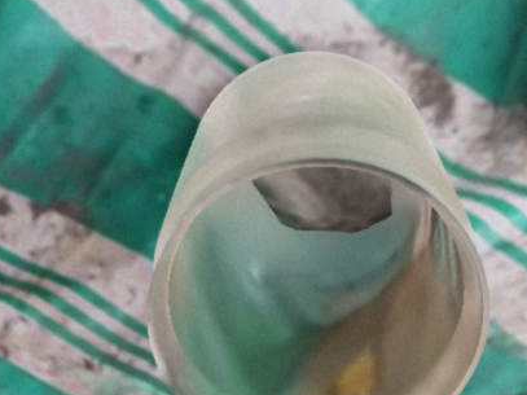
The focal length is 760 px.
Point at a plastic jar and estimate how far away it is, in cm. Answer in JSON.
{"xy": [223, 333], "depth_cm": 31.0}
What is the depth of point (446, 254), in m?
0.299
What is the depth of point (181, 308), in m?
0.288
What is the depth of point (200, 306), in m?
0.307
